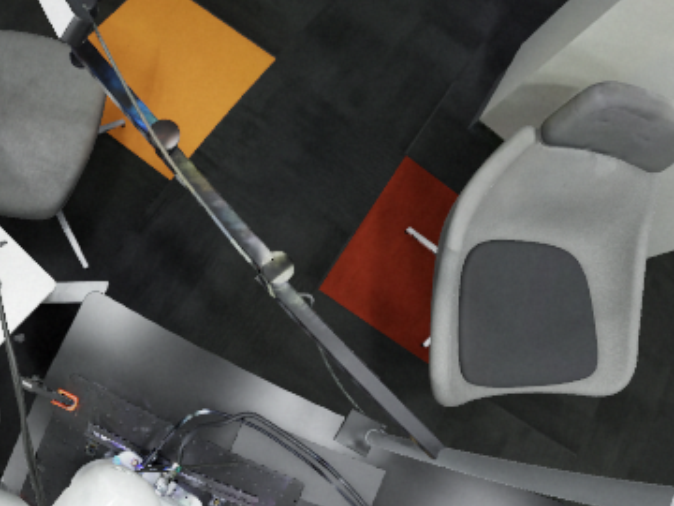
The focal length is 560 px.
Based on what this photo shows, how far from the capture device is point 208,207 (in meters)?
0.645

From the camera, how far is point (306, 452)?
0.952 metres

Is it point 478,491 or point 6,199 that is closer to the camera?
point 478,491

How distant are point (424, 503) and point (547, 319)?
83.7cm

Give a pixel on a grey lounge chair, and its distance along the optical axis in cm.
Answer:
[560, 237], 167.8 cm

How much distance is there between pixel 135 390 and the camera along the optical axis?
2.990ft

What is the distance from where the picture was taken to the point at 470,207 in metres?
1.356

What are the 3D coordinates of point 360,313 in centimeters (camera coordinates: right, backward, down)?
(7.8, -189.3, 20.5)

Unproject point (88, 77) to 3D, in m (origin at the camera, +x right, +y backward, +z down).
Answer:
(-0.685, -1.385, -0.465)

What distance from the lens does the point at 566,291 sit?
1.659 m

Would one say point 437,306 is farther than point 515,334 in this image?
No

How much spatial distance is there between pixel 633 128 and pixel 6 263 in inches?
55.92

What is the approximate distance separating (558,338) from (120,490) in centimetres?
142.4

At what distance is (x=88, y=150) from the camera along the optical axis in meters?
1.387

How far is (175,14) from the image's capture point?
1940 millimetres

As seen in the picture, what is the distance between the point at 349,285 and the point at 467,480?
0.963m

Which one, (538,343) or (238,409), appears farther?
(538,343)

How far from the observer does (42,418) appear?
85.5cm
